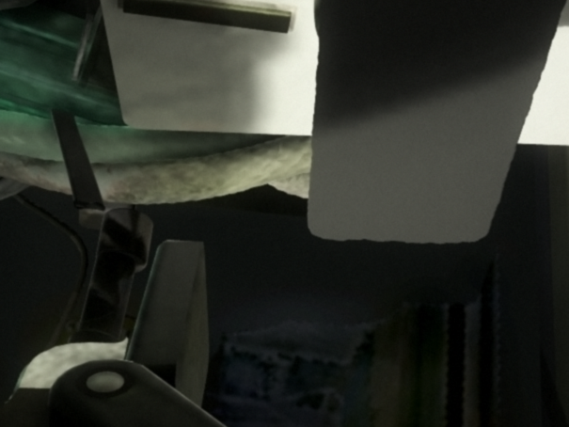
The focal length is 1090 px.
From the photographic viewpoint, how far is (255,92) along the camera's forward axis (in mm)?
423

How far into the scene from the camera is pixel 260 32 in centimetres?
39.3

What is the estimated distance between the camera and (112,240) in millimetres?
593

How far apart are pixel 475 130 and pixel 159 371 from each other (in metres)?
0.163

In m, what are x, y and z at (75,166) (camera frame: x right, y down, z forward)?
(-0.069, -0.015, 0.363)

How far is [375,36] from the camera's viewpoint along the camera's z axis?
0.242 m

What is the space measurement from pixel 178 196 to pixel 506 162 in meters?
0.199

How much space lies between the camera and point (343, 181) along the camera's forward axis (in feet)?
0.958

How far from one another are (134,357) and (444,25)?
0.137 metres

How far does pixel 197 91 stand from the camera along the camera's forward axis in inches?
16.67

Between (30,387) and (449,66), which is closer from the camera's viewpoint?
(30,387)

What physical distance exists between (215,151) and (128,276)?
0.505ft

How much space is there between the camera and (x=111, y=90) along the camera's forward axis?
449mm

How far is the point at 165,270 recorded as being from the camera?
0.147 metres

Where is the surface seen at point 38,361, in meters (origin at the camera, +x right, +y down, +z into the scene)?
(-0.029, 0.018, 0.130)

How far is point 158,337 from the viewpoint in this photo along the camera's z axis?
0.429 ft

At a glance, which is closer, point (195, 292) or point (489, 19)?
point (195, 292)

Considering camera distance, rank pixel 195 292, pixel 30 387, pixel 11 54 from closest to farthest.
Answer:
1. pixel 30 387
2. pixel 195 292
3. pixel 11 54

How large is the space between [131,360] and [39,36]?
35.0 cm

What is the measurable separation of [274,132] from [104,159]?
72 mm

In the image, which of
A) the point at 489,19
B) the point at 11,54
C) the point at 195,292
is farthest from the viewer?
the point at 11,54

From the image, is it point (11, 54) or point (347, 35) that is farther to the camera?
point (11, 54)

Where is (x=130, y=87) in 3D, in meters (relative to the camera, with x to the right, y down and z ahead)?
(-0.059, -0.048, 0.423)
